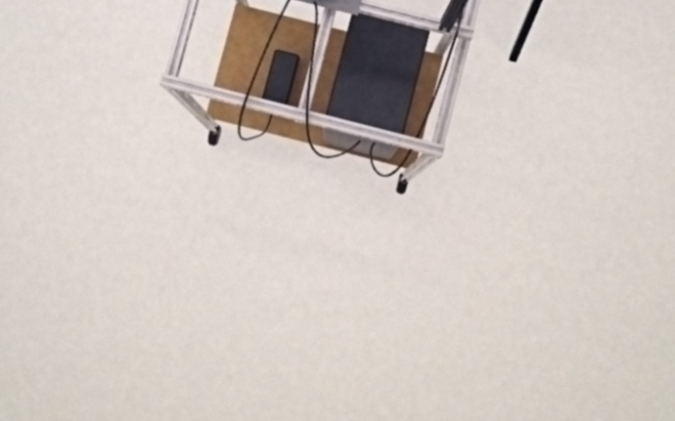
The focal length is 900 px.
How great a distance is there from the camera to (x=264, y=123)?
207.1cm

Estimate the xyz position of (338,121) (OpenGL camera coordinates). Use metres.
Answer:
(0.003, 0.152, -1.528)

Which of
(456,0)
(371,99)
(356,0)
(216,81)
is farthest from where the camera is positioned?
(216,81)

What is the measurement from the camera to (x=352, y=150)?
207.1 cm

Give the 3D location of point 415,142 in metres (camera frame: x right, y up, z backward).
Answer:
(0.133, 0.117, -1.534)

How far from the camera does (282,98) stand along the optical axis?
6.682 feet

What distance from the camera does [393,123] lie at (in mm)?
1772

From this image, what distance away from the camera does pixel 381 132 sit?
1.528 meters

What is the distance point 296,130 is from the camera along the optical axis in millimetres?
2071

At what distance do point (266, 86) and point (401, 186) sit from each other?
417mm

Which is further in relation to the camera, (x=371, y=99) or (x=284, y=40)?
(x=284, y=40)

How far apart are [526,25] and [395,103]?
0.567 meters

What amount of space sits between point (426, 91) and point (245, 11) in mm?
462

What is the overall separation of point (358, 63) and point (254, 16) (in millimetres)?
418

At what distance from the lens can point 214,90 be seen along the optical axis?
1.527 meters

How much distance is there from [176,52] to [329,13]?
0.276 meters

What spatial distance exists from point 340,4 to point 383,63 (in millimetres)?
268

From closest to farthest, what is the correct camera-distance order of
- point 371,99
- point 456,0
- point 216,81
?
point 456,0
point 371,99
point 216,81

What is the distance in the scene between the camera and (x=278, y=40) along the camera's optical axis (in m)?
2.079

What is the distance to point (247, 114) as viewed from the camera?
207.1 cm

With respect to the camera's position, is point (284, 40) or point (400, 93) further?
point (284, 40)

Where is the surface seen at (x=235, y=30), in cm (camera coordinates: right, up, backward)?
(-23.9, 42.1, -207.8)

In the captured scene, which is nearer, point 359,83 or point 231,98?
point 231,98
